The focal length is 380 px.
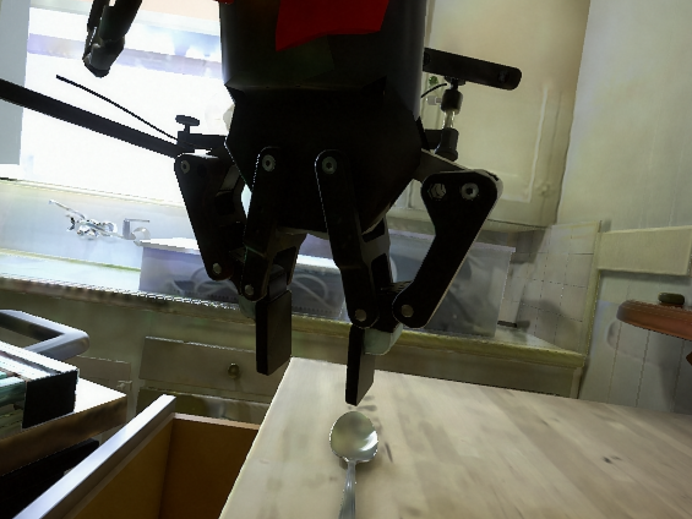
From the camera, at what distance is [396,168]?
0.429ft

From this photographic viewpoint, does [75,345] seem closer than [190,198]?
No

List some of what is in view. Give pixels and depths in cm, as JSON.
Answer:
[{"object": "silver spoon", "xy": [344, 441], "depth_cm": 33.6}, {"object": "container", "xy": [145, 244], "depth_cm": 99.6}]

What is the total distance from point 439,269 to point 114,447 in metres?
0.360

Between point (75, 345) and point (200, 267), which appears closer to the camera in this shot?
point (75, 345)

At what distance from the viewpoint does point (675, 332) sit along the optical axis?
1.765 ft

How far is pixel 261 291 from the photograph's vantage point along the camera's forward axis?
0.549ft

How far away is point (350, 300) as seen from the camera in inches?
5.80

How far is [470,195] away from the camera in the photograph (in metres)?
0.120

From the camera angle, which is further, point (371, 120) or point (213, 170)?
point (213, 170)

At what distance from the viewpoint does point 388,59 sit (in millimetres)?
116

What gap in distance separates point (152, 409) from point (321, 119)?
411 mm

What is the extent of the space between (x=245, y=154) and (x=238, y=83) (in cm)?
3.2

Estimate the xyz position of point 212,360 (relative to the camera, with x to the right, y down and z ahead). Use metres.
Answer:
(-0.331, 0.251, 0.942)

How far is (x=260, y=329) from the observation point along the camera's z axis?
17.5 centimetres

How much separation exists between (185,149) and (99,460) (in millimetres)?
509

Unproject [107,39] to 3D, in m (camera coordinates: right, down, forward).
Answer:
(-0.104, -0.095, 0.165)

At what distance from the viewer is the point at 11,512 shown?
31.1 cm
